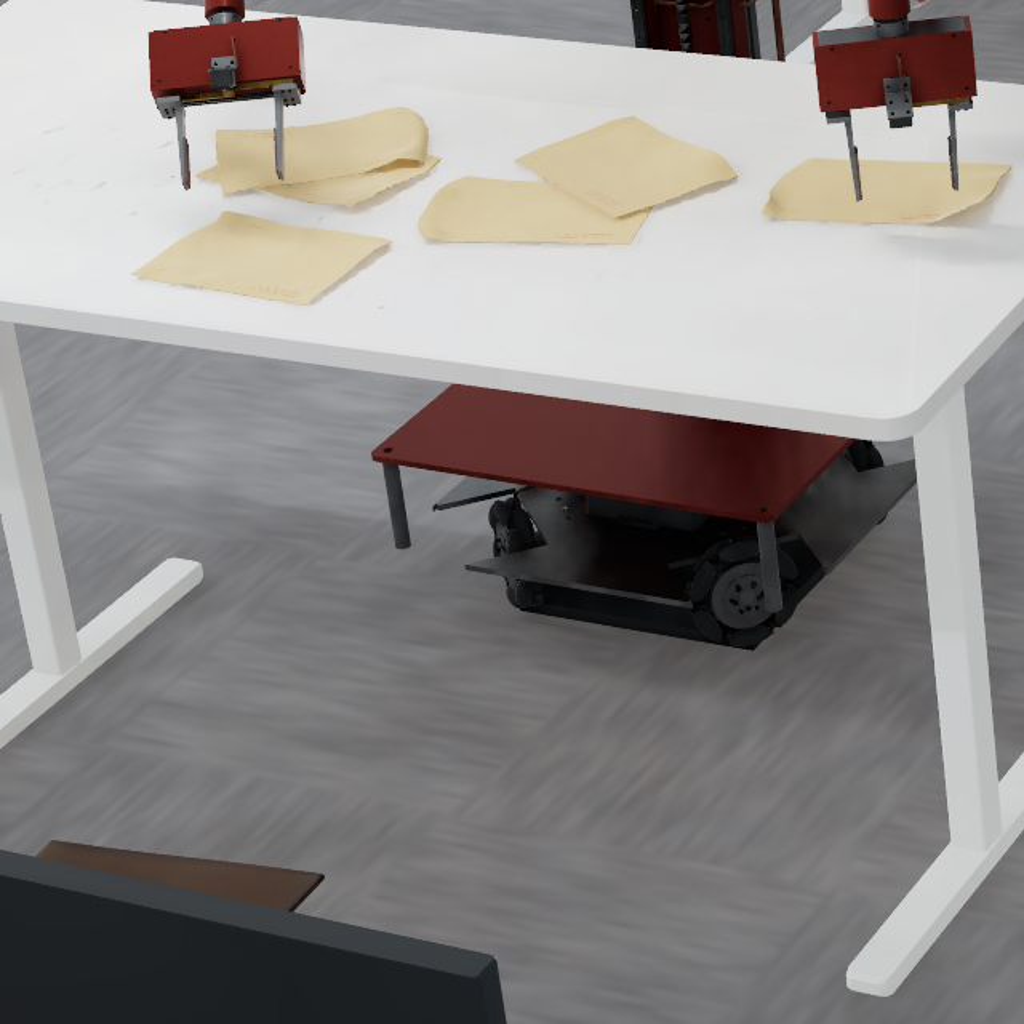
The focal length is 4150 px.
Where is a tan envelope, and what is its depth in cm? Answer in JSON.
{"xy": [461, 223], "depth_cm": 447.1}
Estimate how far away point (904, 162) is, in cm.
450.7
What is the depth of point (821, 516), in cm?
517.5
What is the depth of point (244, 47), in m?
4.486
